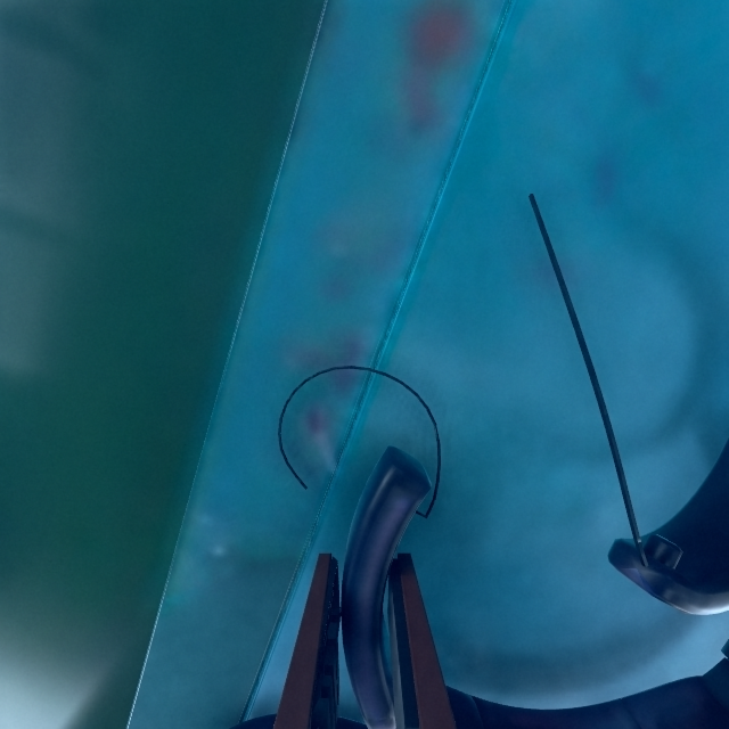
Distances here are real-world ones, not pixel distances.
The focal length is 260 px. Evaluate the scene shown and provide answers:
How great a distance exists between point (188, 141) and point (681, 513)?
0.196 m

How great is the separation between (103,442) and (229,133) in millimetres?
129

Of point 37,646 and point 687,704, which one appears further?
point 37,646

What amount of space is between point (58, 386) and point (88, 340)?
0.024 meters

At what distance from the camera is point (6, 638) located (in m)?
0.128

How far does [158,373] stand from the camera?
4.09 inches

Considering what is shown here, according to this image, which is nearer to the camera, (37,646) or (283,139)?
(283,139)

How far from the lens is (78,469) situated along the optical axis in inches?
4.40

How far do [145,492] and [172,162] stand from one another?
13.0 centimetres

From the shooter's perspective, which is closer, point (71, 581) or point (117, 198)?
point (117, 198)

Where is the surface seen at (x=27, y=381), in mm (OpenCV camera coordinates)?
(-135, 7, 106)

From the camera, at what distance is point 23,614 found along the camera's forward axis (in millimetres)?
125

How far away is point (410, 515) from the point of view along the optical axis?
7.7cm

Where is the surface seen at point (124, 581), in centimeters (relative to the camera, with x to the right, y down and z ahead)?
(-11.0, 10.0, 12.1)

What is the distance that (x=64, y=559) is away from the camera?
0.392 feet

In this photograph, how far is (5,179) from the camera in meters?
0.093

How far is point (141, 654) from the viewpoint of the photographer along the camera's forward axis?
0.128m

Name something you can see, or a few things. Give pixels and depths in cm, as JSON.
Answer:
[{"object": "black headband", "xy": [378, 510], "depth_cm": 7.7}]
